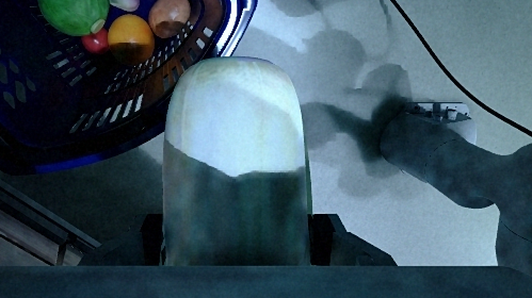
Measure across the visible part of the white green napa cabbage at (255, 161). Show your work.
True span ~ 6.2 cm
Opposite edges: (163, 161), (309, 161)
Apparent span = 309 - 163 = 146 px
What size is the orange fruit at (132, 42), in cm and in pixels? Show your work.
True span ~ 8.3 cm
Opposite edges: (119, 17), (142, 62)
Apparent span = sqrt((142 - 119)**2 + (62 - 17)**2) = 51 px
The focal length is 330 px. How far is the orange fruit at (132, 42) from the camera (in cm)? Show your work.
Distance = focal length * true span / apparent span = 330 * 8.3 / 51 = 53.7 cm
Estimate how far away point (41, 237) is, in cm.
30.5
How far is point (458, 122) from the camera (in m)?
0.70
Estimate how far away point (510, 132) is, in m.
0.82
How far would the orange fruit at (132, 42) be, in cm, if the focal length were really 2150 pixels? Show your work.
Distance = focal length * true span / apparent span = 2150 * 8.3 / 51 = 349.9 cm
